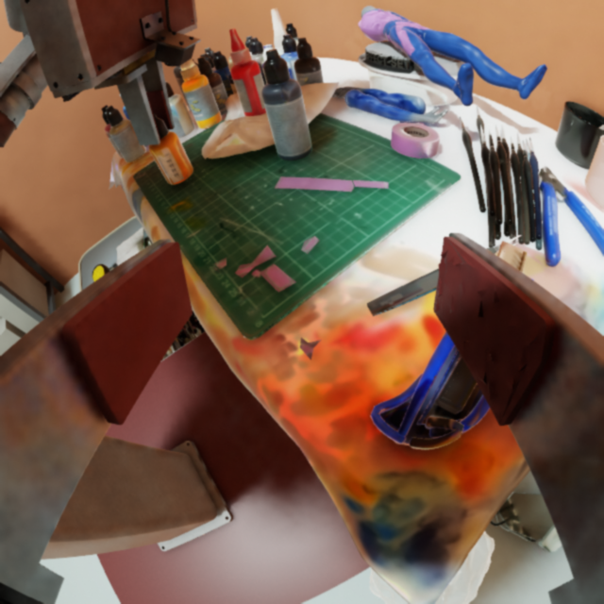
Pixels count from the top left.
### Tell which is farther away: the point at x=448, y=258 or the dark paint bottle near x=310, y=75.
the dark paint bottle near x=310, y=75

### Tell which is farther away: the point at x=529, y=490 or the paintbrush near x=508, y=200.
the point at x=529, y=490

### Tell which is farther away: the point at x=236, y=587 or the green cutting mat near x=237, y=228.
the point at x=236, y=587

